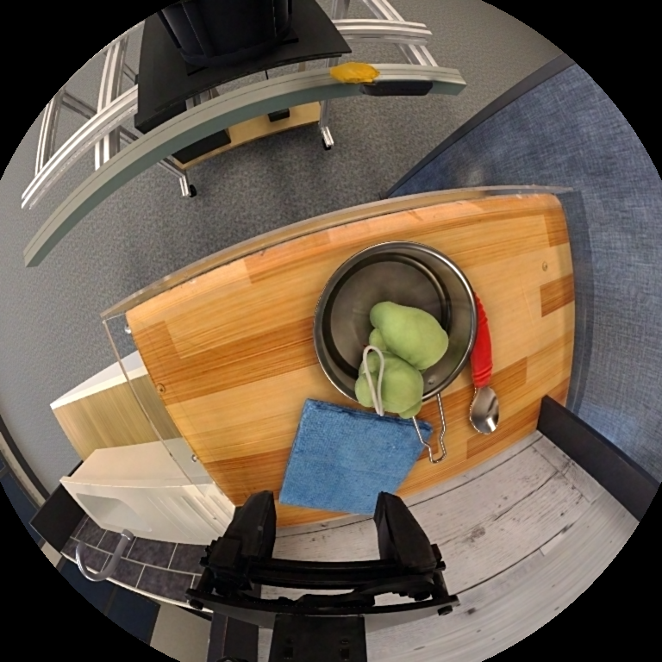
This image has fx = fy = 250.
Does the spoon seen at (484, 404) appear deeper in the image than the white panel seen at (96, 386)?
No.

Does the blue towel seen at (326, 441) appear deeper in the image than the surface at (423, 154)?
No.

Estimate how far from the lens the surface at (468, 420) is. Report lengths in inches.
7.4 in.

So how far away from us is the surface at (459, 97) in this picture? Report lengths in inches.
23.4 in.

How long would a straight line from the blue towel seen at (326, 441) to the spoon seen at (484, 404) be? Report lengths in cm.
14.0 cm.

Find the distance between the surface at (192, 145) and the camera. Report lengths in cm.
45.7 cm.

